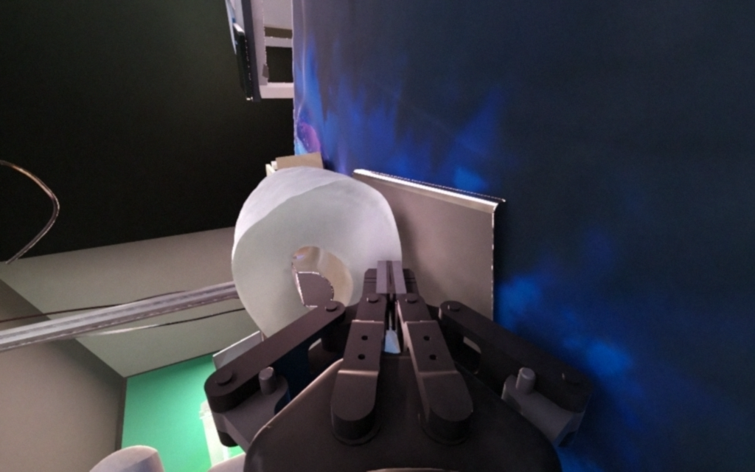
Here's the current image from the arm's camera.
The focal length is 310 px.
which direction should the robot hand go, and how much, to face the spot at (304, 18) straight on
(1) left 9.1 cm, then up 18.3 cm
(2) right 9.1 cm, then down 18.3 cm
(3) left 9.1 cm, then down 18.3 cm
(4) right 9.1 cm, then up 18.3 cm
1
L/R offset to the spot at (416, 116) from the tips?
right 1.7 cm
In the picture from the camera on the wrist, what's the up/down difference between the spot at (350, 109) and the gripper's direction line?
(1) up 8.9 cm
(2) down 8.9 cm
1
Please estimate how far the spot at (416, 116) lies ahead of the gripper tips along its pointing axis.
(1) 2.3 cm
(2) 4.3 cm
2
